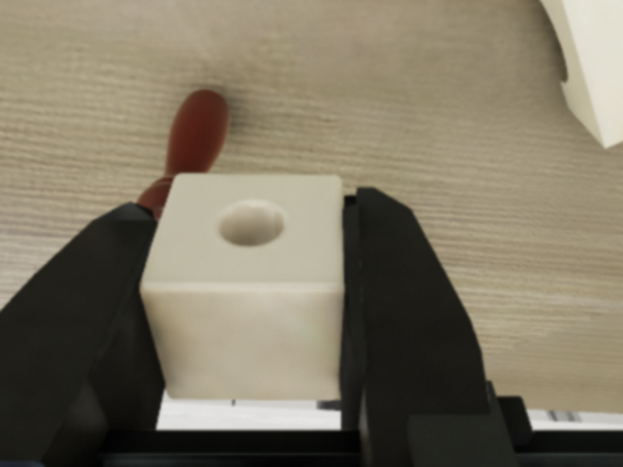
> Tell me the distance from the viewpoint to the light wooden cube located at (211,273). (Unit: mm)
about 76 mm
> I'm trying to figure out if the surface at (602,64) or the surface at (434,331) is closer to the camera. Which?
the surface at (434,331)
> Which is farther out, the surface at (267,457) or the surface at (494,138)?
the surface at (494,138)
